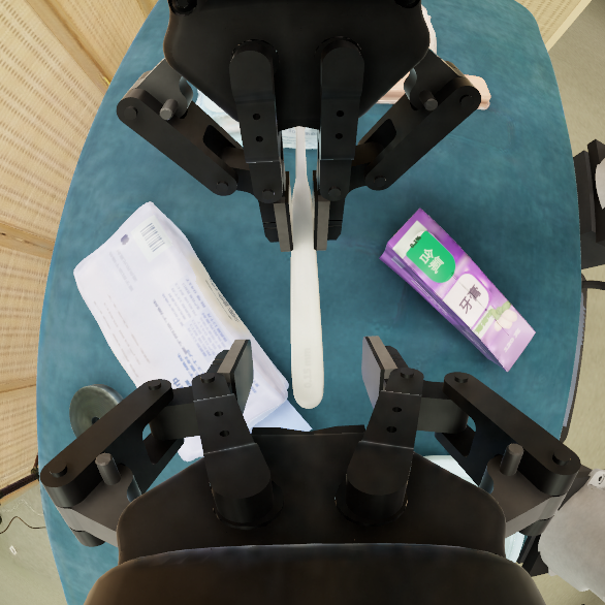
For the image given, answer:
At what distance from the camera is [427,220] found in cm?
30.1

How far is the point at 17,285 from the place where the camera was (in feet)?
2.570

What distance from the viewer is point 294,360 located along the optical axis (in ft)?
0.534

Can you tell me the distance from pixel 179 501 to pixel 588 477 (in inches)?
20.70

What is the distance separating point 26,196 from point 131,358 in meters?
0.816

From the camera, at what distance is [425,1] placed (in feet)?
1.220

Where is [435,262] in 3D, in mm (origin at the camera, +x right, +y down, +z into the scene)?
(125, -38, 297)

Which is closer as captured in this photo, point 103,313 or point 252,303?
point 103,313

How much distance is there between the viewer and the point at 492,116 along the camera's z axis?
354 millimetres

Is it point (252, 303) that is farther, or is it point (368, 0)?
point (252, 303)

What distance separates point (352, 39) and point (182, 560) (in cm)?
11.8

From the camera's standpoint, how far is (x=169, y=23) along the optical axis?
7.0 cm

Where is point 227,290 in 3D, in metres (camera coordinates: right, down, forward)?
(-0.078, -0.012, 0.344)

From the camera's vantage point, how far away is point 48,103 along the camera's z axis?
54.3cm

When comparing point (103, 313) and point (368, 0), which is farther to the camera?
point (103, 313)

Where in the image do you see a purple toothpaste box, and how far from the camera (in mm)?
(451, 278), 297 mm

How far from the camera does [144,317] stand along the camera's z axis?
0.873 feet

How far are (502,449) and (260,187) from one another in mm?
125

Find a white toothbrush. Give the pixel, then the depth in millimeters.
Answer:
(303, 258), 166 millimeters
